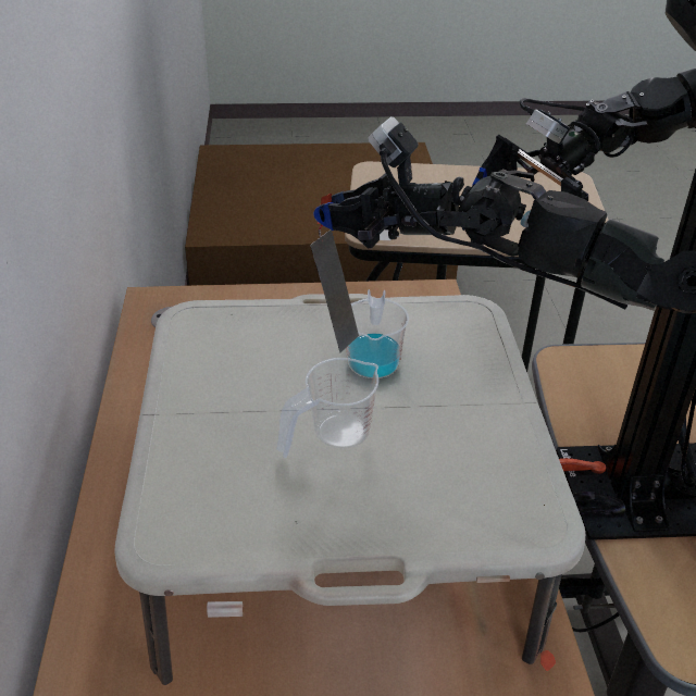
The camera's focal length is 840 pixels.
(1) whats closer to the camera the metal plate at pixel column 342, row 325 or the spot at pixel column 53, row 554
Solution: the metal plate at pixel column 342, row 325
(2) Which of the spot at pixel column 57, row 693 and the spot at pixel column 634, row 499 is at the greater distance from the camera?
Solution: the spot at pixel column 634, row 499
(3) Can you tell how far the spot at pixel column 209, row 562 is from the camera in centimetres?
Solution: 93.6 centimetres
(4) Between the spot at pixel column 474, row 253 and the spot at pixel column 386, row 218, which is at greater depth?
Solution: the spot at pixel column 474, row 253
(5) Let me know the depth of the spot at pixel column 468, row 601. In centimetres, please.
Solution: 116.2 centimetres
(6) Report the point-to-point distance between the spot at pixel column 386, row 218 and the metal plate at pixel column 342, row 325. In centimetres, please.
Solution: 18.8 centimetres
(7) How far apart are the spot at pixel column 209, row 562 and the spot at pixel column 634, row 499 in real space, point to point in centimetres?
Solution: 68.8 centimetres
